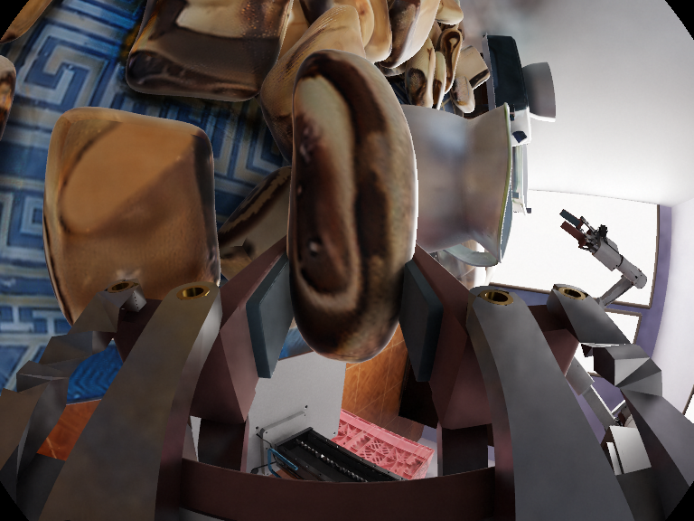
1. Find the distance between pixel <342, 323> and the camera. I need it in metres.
0.073 metres
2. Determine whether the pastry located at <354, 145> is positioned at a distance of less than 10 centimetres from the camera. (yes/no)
yes
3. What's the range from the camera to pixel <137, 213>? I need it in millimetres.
102 millimetres
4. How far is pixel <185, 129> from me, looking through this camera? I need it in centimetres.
12.1 centimetres
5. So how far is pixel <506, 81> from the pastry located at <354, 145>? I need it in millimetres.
844 millimetres
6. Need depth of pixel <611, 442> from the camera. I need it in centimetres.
28.8 centimetres
